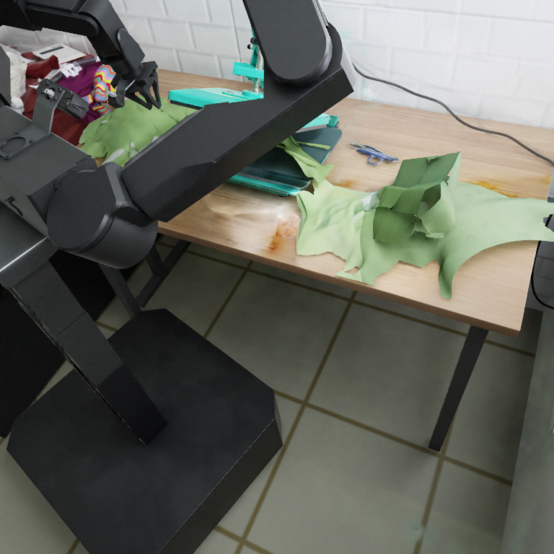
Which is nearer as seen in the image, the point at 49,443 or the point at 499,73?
the point at 499,73

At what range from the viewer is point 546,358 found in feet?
4.89

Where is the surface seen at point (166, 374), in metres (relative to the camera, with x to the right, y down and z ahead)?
(-0.334, 0.293, 1.509)

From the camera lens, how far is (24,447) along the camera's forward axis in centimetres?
141.0

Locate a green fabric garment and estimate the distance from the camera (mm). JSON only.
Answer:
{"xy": [292, 147], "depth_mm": 1184}

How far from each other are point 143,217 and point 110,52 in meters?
0.56

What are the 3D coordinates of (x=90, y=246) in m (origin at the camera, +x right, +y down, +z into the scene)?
(-0.253, -0.042, 0.679)

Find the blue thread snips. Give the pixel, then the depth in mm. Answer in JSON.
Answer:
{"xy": [369, 151], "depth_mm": 1233}

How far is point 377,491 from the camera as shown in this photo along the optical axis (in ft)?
4.80

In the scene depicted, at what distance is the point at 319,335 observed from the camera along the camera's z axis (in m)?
1.82

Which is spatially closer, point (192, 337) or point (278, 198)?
point (278, 198)

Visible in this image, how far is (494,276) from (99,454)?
110.8 cm

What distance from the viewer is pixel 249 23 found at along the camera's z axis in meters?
1.41

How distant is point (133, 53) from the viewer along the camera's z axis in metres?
1.08

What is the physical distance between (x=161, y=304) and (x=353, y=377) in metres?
0.81

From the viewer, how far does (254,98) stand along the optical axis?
1100 mm

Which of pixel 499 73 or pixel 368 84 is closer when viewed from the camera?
pixel 499 73

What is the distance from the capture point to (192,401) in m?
1.44

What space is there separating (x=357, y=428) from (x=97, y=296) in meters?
1.16
